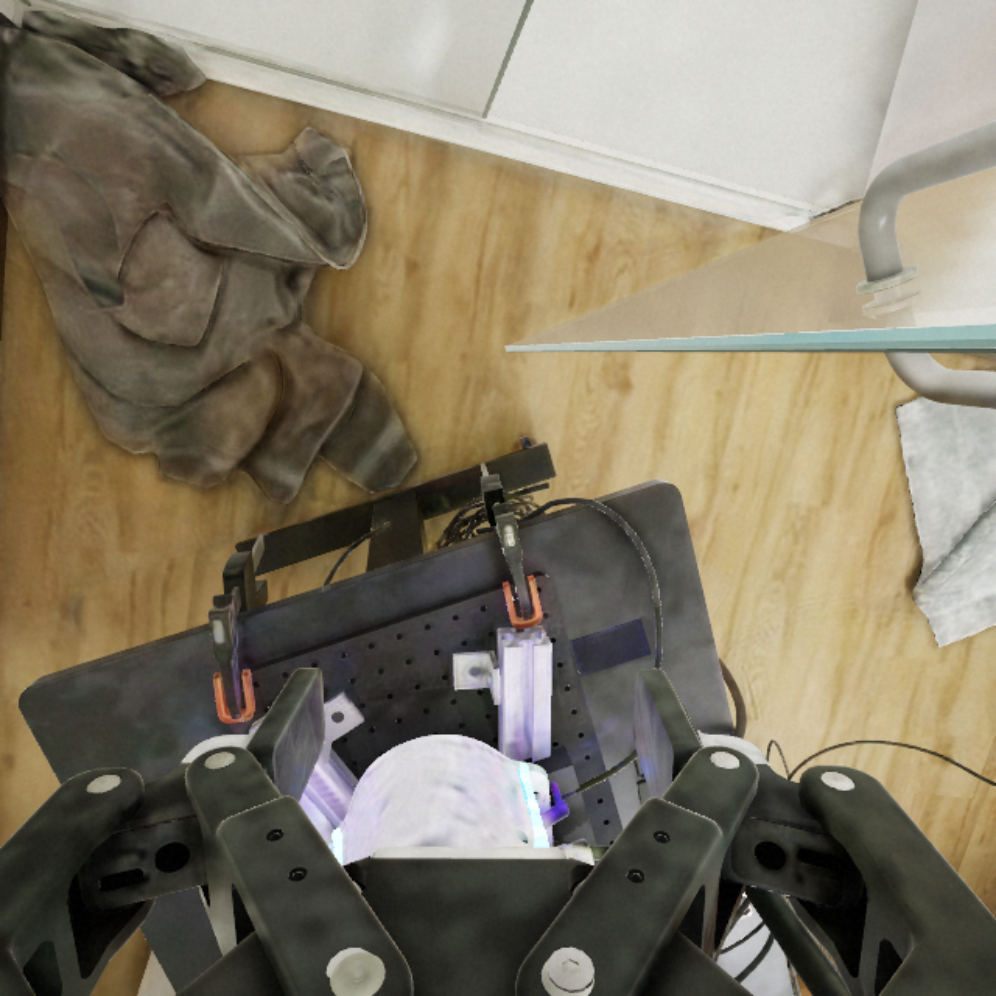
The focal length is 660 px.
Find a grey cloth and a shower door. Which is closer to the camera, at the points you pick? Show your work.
Grey cloth: at (159, 302), depth ~ 109.2 cm
Shower door: at (859, 263), depth ~ 50.3 cm
Compare the depths: 50.3 < 109.2
Closer: shower door
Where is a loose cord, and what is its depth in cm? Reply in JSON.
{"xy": [655, 590], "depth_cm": 57.5}
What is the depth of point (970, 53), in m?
1.126
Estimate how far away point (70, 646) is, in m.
1.275
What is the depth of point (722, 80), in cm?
123.0
